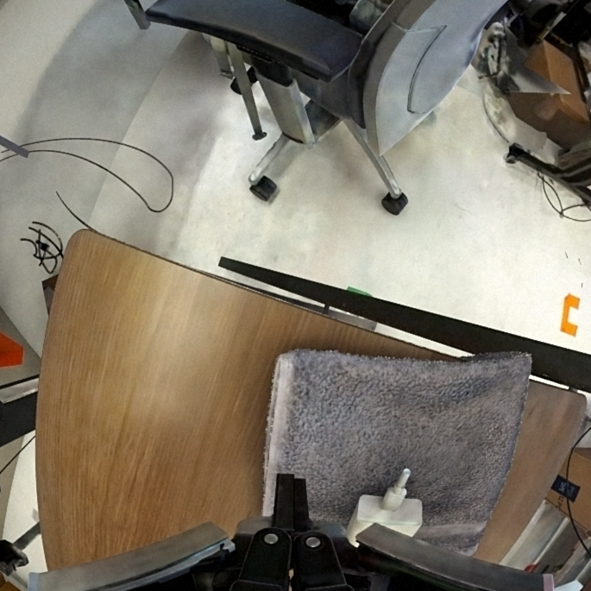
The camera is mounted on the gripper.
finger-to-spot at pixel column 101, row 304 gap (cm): 16.2
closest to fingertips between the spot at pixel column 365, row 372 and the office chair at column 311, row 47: spot at pixel column 365, row 372
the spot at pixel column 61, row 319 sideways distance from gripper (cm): left: 16.5
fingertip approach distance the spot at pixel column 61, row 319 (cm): 6.7
